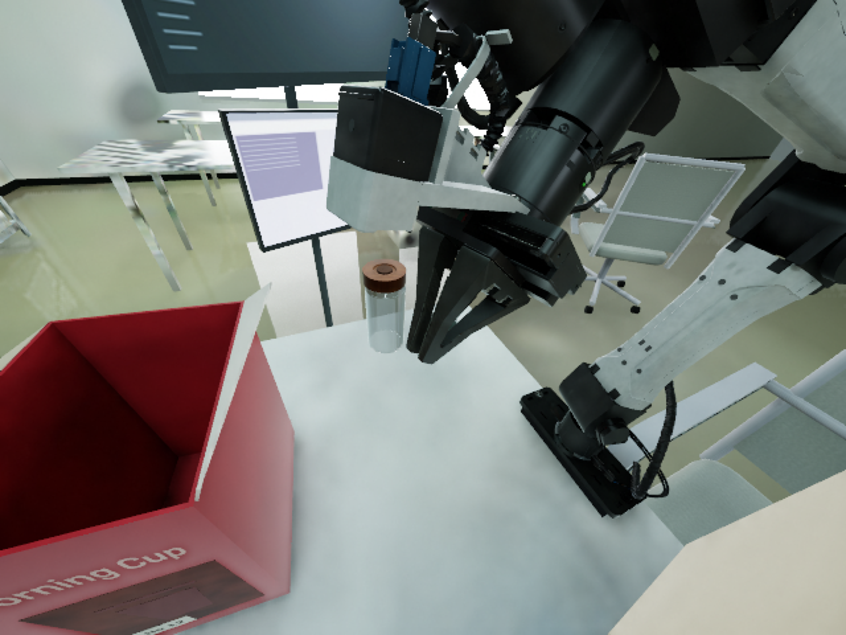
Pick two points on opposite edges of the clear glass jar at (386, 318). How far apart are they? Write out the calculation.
Actual span ≈ 7.2 cm
Edge pixels: (366, 318), (404, 318)
Span in pixels = 404 − 366 = 38 px
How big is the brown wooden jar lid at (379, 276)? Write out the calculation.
Actual span ≈ 7.6 cm
Edge pixels: (362, 276), (405, 276)
Span in pixels = 405 − 362 = 43 px
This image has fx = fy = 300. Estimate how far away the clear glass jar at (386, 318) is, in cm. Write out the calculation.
Depth = focal length × actual span ÷ span in pixels = 300 × 7.2 ÷ 38 = 56.8 cm
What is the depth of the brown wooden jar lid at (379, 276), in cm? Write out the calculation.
Depth = focal length × actual span ÷ span in pixels = 300 × 7.6 ÷ 43 = 53.0 cm
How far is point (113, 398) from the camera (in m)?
0.326
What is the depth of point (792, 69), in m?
0.155
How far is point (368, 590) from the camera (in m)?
0.337
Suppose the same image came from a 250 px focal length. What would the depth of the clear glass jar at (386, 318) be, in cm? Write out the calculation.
Depth = focal length × actual span ÷ span in pixels = 250 × 7.2 ÷ 38 = 47.4 cm
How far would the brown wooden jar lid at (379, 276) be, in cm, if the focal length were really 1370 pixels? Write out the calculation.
Depth = focal length × actual span ÷ span in pixels = 1370 × 7.6 ÷ 43 = 242.1 cm
